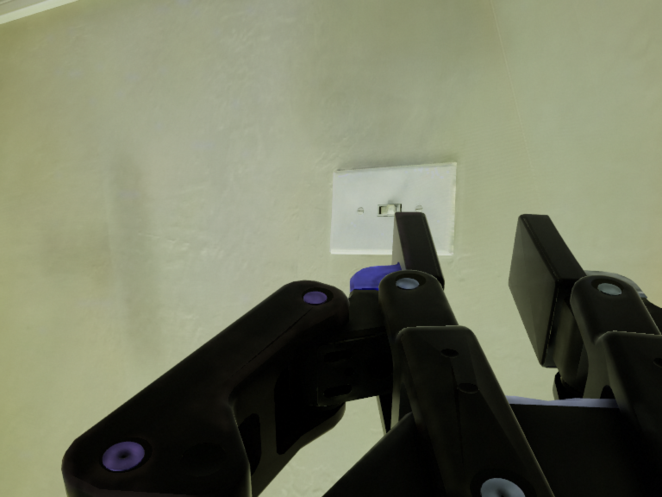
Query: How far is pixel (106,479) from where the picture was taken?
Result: Roughly 8.0 cm.
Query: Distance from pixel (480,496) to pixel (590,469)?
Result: Roughly 2.3 cm.
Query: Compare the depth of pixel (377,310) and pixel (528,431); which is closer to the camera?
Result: Pixel (528,431).
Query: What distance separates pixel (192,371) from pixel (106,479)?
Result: Roughly 2.3 cm.
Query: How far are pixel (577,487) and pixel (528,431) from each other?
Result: Roughly 1.1 cm.
